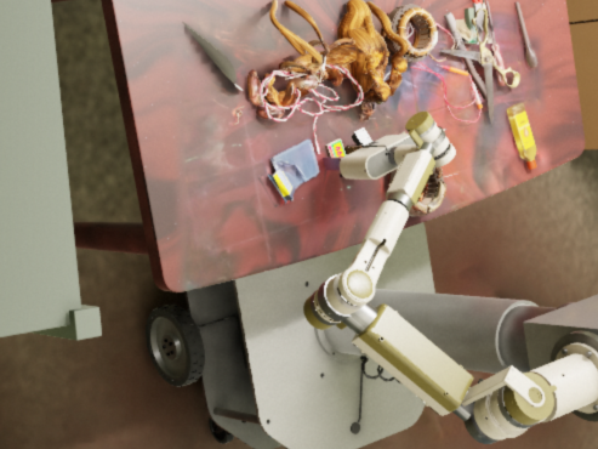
i need the depth for the translucent plastic sleeve at (x=302, y=157)

3.01 metres.

Quick one: depth of the scissors at (x=488, y=62)?

3.29 metres.

Which is nearer to the camera, would you say: the surface at (x=272, y=158) or the surface at (x=157, y=444)?

The surface at (x=272, y=158).

In this photo, does the surface at (x=514, y=306) lie less than 1.9 metres from the point the shot was taken from? (yes/no)

No.

In the actual world, the scissors at (x=488, y=62) is how far from the translucent plastic sleeve at (x=302, y=157)?

0.53 metres.

Guess how far the surface at (x=23, y=159) is from the lens.

1.47 metres.

How far from the camera would you say the surface at (x=455, y=199) is?

3.28 metres.

From the surface at (x=23, y=159), how far is the surface at (x=514, y=306)?

1.78 metres.

